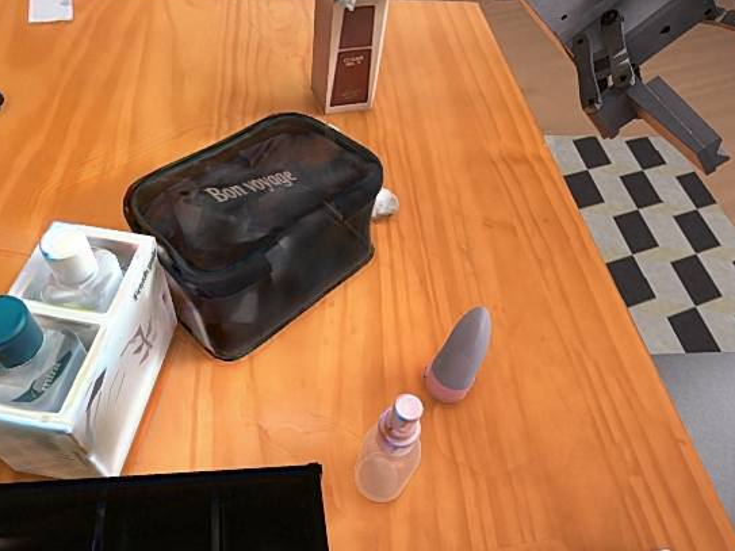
Please tell me whether pixel <603, 148> or the small spray bottle at <386, 481> is farther from the camera.
(A) pixel <603, 148>
(B) the small spray bottle at <386, 481>
=> A
What's the range from the camera to pixel <196, 280>?
(A) 0.167 m
(B) 0.090 m
(C) 0.311 m
(D) 0.048 m
=> C
Depth reading at the black zippered pouch at <230, 232>?
(A) 0.115 m
(B) 0.196 m
(C) 0.336 m
(D) 0.576 m
=> C
Camera-to-brown cardboard box at <351, 57> range?
(A) 0.521 m
(B) 0.791 m
(C) 1.201 m
=> A
What's nearer the camera in this picture, pixel <691, 251> or pixel <144, 483>?
(A) pixel <691, 251>
(B) pixel <144, 483>
=> B
What's farther from the viewpoint: pixel <53, 544> or pixel <333, 30>?
(A) pixel <53, 544>
(B) pixel <333, 30>
=> B
If you stretched a string from the brown cardboard box at <351, 57> straight to the small spray bottle at <386, 481>, how long would it be?
(A) 1.501 m
(B) 0.397 m
(C) 0.964 m
(D) 0.619 m
=> B
